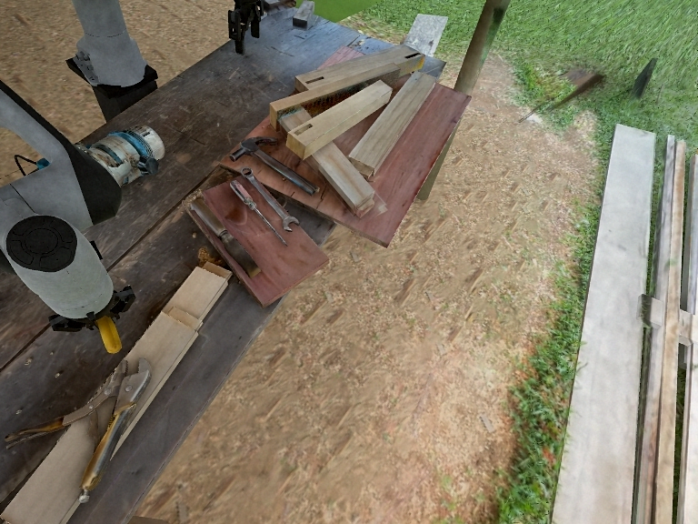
depth of the spot at pixel [244, 201] (m): 1.000
depth order the wood handled chisel seen at [196, 196] vs the light wood beam seen at [321, 161] - farther: light wood beam
farther one between the spot at pixel [349, 147] and the spot at pixel [320, 40]: spot at pixel [320, 40]
depth to the spot at pixel [362, 200] (m): 1.042
the spot at pixel [97, 95] distance to camera (m): 1.290
the spot at pixel [350, 73] depth (from camera) (m): 1.332
the spot at pixel [405, 184] z-depth (m): 1.155
line length the light wood beam seen at [321, 161] to the wood handled chisel seen at [196, 196] (m): 0.339
